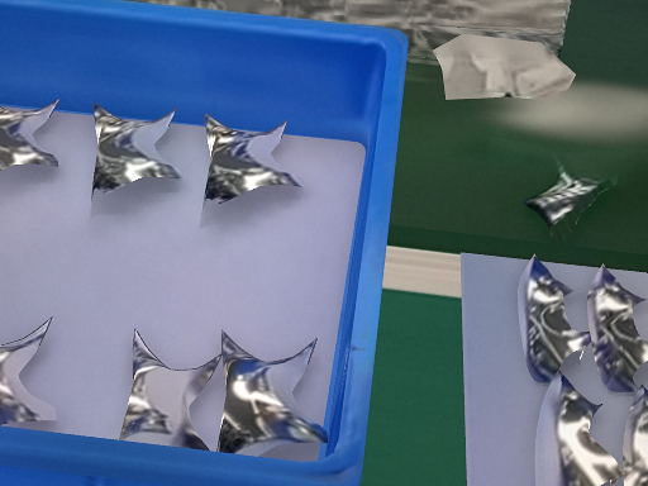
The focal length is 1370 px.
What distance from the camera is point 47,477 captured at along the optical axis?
0.644 m

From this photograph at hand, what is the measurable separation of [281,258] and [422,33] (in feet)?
1.566

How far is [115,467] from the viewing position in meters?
0.615

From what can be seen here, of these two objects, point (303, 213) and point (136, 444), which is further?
point (303, 213)

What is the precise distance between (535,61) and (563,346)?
17.52 inches

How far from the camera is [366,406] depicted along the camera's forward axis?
64.6 centimetres

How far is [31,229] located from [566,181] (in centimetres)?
47.6

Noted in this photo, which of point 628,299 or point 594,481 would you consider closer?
point 594,481

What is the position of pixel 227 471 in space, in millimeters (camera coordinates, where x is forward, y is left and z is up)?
(612, 43, -102)

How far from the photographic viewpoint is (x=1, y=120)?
2.910 ft

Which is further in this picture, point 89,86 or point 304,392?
point 89,86

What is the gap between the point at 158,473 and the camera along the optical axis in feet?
2.018

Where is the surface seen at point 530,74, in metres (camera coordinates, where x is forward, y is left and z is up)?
(1.250, -0.189, 0.154)

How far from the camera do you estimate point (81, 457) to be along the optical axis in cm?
61.3

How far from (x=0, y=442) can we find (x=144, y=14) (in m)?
0.367

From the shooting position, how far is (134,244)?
83.7cm

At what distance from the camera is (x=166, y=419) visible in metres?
0.700
